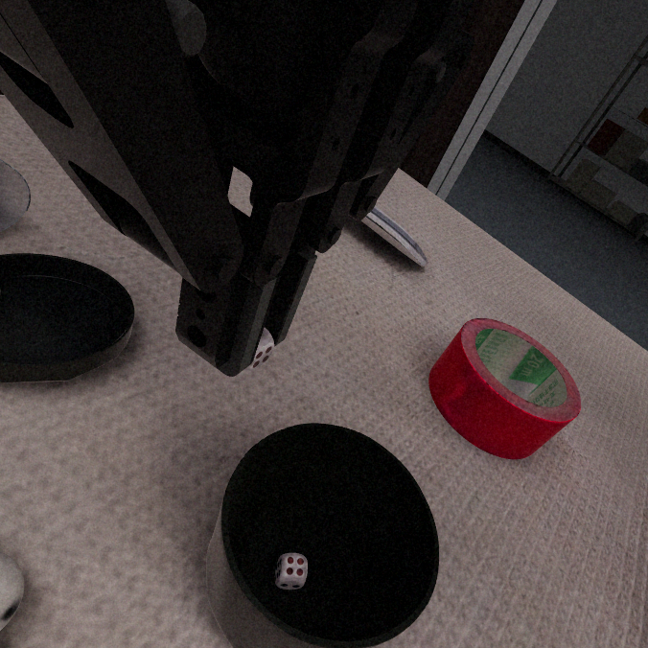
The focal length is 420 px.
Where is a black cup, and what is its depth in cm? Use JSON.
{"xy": [302, 484], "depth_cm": 18.7}
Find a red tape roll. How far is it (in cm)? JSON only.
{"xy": [482, 374], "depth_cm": 27.4}
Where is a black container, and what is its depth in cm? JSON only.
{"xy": [36, 309], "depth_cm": 21.9}
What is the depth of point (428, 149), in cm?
100.0
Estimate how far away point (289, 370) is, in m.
0.273
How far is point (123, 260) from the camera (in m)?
0.281
